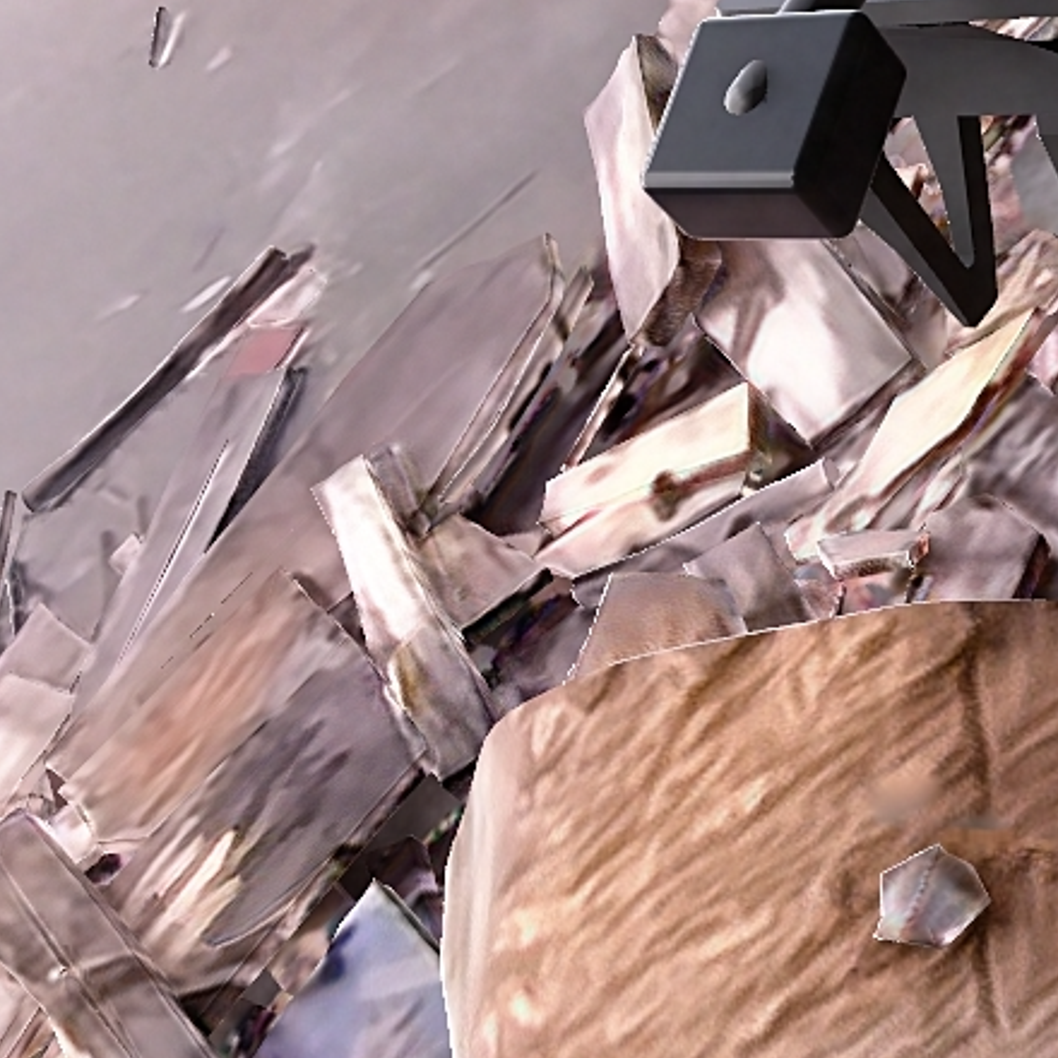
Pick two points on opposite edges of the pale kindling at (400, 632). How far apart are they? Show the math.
Real size ~ 2.6 cm
Endpoints: (368, 649), (441, 611)
Size in the image = sqrt((441 - 368)**2 + (649 - 611)**2) = 82 px
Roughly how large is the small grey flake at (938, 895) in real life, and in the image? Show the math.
Real size ~ 1.9 cm
Endpoints: (875, 930), (976, 875)
Size in the image = sqrt((976 - 875)**2 + (930 - 875)**2) = 115 px
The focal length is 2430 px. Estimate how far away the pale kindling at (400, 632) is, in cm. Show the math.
Distance from the camera = focal length * real size / size in the image = 2430 * 2.6 / 82 = 77.0 cm
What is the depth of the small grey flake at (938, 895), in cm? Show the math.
Distance from the camera = focal length * real size / size in the image = 2430 * 1.9 / 115 = 40.1 cm
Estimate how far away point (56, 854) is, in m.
0.73
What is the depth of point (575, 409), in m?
0.82
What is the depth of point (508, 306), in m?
0.83
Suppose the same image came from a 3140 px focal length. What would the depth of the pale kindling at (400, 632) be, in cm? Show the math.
Distance from the camera = focal length * real size / size in the image = 3140 * 2.6 / 82 = 99.6 cm
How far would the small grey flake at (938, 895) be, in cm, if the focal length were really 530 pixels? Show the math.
Distance from the camera = focal length * real size / size in the image = 530 * 1.9 / 115 = 8.8 cm
